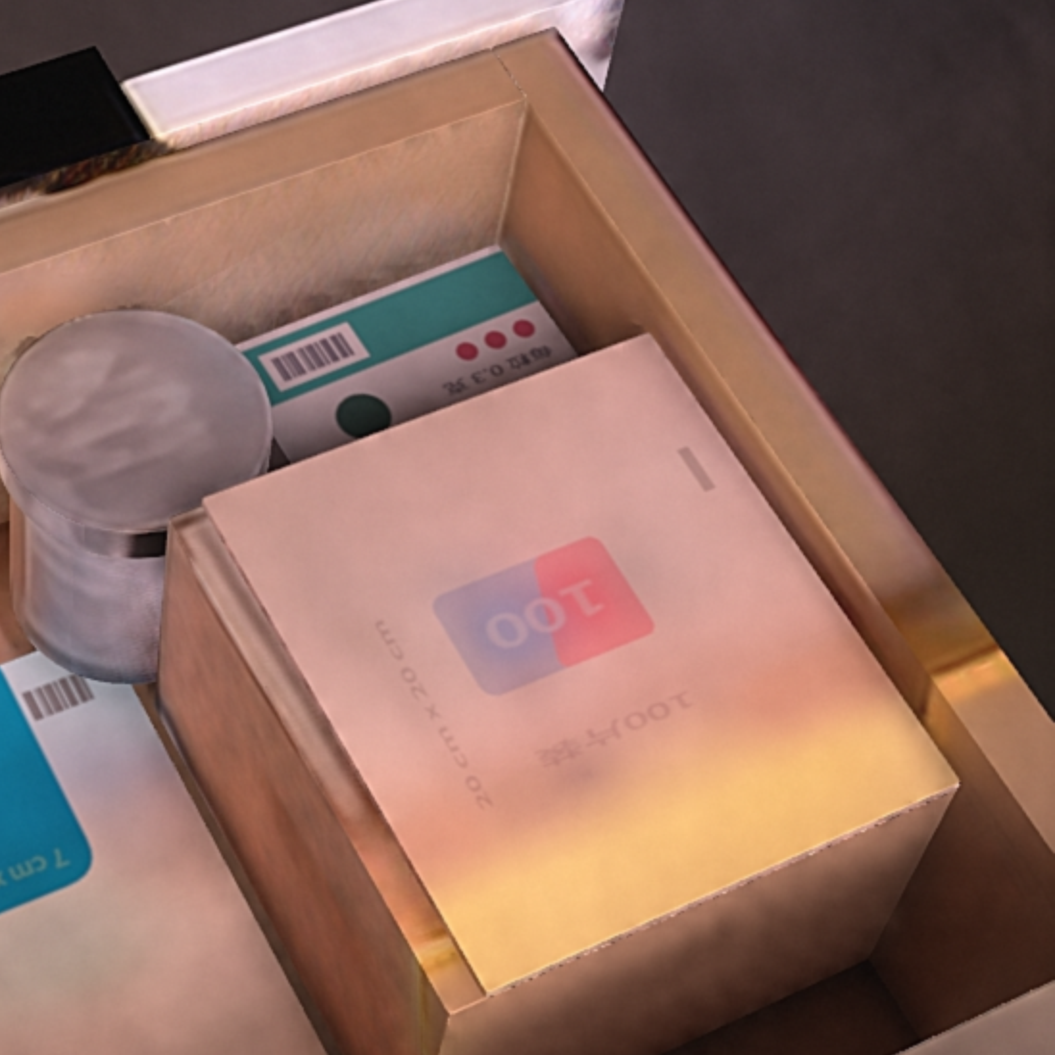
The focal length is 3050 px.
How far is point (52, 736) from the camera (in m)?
0.721
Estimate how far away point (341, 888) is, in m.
0.640
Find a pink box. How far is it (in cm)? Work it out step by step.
Location: (571, 750)
Opposite edges: (385, 428), (711, 1029)
Apparent span = sqrt((711 - 385)^2 + (1029 - 428)^2) = 684 px
Physical span: about 15.2 cm
Depth = focal length * physical span / apparent span = 3050 * 15.2 / 684 = 67.8 cm
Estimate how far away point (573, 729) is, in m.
0.639
